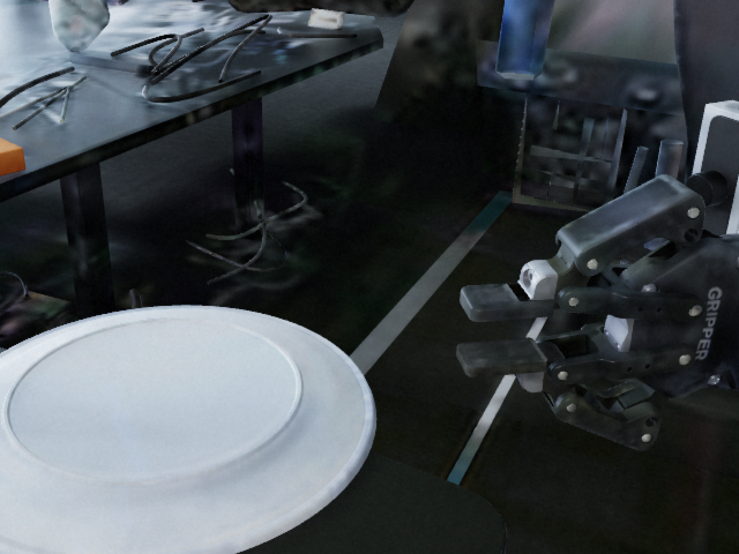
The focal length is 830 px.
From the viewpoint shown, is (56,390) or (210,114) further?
(210,114)

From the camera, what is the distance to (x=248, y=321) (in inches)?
16.59

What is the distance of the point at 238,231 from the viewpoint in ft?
7.489

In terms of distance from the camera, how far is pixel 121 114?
4.400ft

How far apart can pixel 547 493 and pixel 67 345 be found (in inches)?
44.17

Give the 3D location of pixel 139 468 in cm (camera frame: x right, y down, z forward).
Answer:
(-8.7, 7.3, 31.1)

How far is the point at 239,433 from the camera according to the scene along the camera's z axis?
13.11 inches

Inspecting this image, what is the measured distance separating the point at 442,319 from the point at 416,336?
0.347 feet

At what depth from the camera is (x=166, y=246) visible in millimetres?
2212

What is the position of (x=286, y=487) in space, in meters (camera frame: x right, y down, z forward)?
(-0.031, 0.080, 0.313)

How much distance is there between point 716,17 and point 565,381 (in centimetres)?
157.5

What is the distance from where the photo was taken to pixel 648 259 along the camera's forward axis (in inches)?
15.07

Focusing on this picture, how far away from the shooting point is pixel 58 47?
1832mm

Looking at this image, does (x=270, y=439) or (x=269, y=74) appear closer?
(x=270, y=439)

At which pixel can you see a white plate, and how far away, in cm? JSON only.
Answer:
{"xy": [146, 471], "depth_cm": 31.0}

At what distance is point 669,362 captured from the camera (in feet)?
1.261

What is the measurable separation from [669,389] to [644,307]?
0.183ft

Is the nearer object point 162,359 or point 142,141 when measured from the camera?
point 162,359
